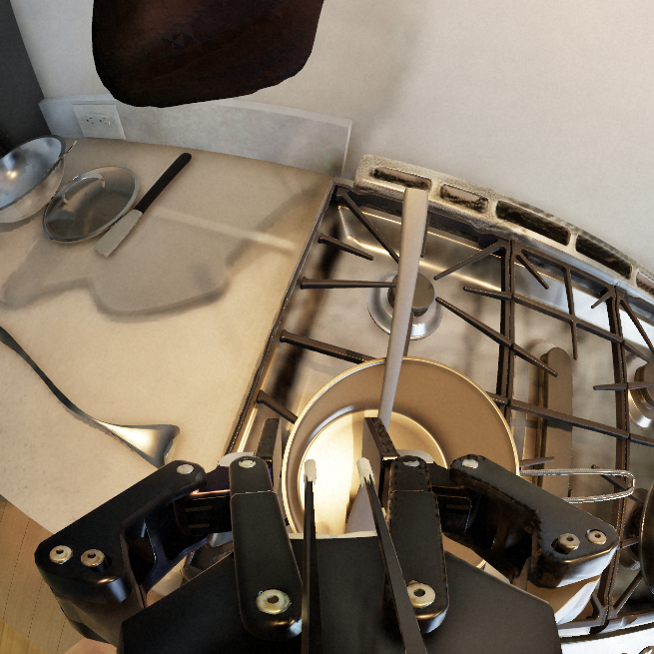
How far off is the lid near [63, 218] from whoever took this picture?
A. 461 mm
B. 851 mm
A

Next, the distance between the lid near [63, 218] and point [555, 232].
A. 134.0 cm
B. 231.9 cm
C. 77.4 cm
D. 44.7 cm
C

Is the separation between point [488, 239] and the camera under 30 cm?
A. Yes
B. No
B

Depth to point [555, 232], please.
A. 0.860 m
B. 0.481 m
B

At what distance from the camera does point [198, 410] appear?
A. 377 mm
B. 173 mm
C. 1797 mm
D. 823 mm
A

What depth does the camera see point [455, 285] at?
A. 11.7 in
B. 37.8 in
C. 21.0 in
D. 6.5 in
C

